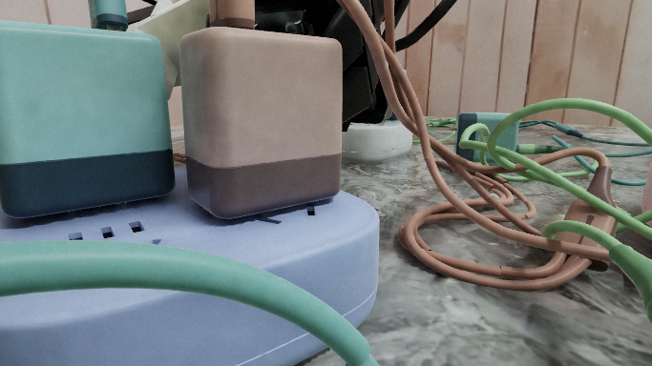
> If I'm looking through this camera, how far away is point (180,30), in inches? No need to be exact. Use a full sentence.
Measured from the camera, point (180,30) is 7 in away.
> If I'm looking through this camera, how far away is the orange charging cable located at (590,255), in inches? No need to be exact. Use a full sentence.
The camera depth at the orange charging cable located at (590,255) is 4 in.
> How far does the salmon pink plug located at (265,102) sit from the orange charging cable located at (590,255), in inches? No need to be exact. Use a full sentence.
The orange charging cable located at (590,255) and the salmon pink plug located at (265,102) sit about 4 in from each other.
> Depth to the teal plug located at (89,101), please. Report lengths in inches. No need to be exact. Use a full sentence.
The teal plug located at (89,101) is at a depth of 4 in.
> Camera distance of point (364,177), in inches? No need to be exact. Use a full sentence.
Point (364,177) appears at a camera distance of 10 in.
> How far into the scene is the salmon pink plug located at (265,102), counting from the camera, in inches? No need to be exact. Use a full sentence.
Along the camera's viewing axis, the salmon pink plug located at (265,102) is 4 in out.
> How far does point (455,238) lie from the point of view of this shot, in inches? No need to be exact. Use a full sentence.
From the lens, point (455,238) is about 6 in away.
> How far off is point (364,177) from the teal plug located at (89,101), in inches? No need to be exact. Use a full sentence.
The real-world distance between the teal plug located at (89,101) and point (364,177) is approximately 8 in.
